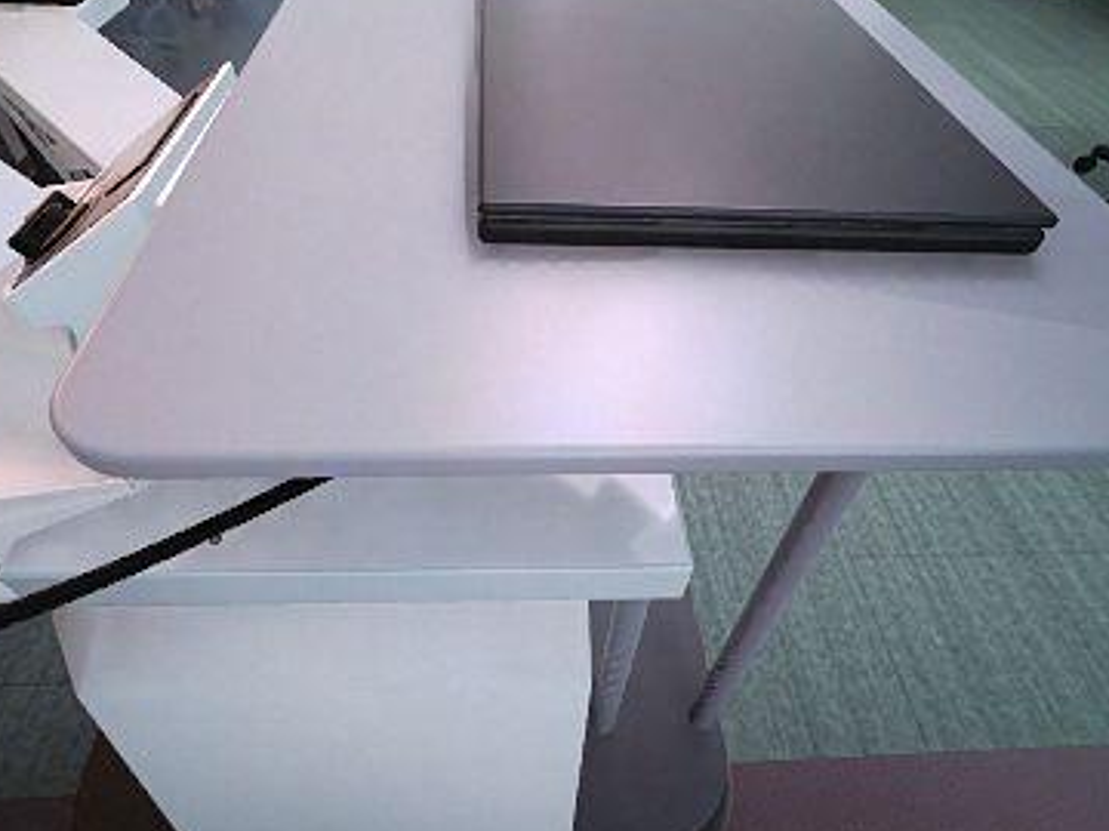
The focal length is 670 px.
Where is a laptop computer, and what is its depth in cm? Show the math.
Location: (808, 90)
Endpoints: (477, 97), (945, 107)
Size in pixels = √((945 − 477)² + (107 − 97)²) = 468 px
Physical size ≈ 22.8 cm
Depth = focal length × physical size / size in pixels = 670 × 22.8 / 468 = 32.6 cm
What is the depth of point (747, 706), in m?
0.941
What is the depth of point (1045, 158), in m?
0.340
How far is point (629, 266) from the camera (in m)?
0.255
